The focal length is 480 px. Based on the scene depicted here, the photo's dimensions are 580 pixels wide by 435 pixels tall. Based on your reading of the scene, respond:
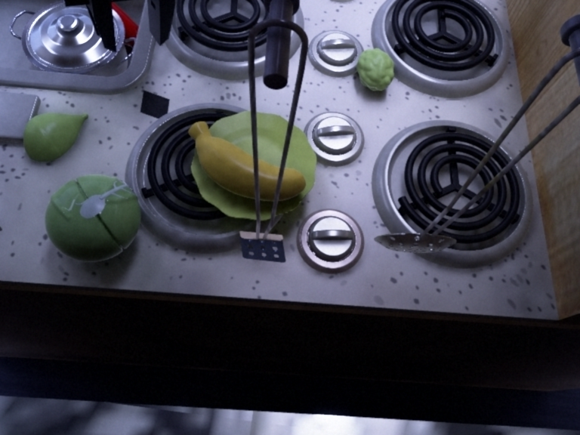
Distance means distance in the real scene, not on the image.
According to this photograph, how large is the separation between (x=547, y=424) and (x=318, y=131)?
0.792 m

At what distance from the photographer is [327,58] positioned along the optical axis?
0.449 meters

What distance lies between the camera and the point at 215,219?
37.6 centimetres

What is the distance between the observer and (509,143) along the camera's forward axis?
17.30 inches

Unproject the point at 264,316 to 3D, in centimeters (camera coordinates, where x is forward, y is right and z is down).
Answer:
(40.5, -2.1, 8.3)

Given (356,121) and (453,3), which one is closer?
(356,121)

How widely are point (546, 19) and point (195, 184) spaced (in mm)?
343

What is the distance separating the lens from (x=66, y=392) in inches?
33.16

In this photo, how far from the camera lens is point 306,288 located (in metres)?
0.372

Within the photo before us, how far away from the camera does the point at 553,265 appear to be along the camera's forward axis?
1.280 ft

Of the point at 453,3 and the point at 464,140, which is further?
the point at 453,3

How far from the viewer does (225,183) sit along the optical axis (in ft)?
1.161

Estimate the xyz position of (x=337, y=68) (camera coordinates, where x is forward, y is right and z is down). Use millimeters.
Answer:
(450, 44, -140)

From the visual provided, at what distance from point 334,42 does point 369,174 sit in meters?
0.132

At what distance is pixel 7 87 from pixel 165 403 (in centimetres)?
61.5

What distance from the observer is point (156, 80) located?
438mm

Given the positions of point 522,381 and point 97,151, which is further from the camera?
point 522,381
